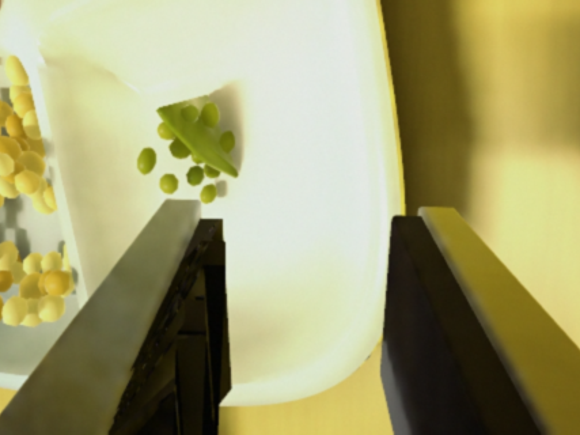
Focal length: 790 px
how much farther is the spot at pixel column 323, row 53 compared to the spot at pixel column 385, row 220
[cm]
Answer: 2.1 centimetres
Assess if the spot at pixel column 328, row 347 is at a larger distance from the camera than the spot at pixel column 413, row 377.
Answer: yes
Depth ordering question: the spot at pixel column 390, row 411 in front of the spot at pixel column 439, row 170 relative to the camera?
Answer: yes
So how far away from us is the spot at pixel column 109, row 171 in this picture? [cm]
Answer: 17.2 centimetres
